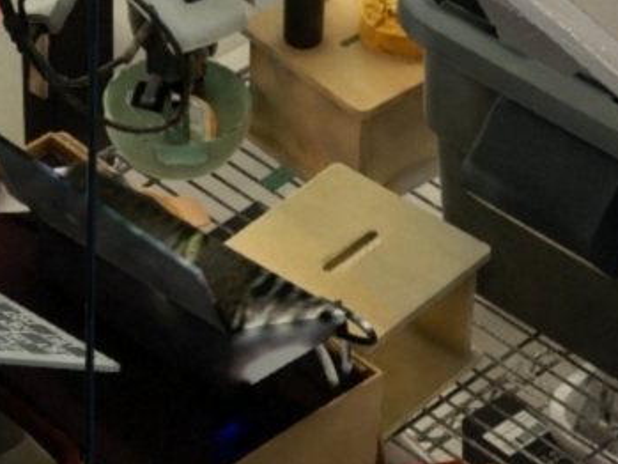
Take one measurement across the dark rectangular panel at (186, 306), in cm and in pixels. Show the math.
Physical size ~ 8.6 cm
Endpoints: (158, 355), (223, 244)
Size in pixels = sqrt((223 - 158)**2 + (355 - 244)**2) = 129 px
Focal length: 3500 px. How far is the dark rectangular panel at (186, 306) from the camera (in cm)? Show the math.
Depth = focal length * physical size / size in pixels = 3500 * 8.6 / 129 = 233.3 cm
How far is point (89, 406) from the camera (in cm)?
165.1
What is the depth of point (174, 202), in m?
2.70
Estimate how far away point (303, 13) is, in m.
2.74
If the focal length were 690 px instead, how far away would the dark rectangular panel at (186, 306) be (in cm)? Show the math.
Depth = focal length * physical size / size in pixels = 690 * 8.6 / 129 = 46.0 cm
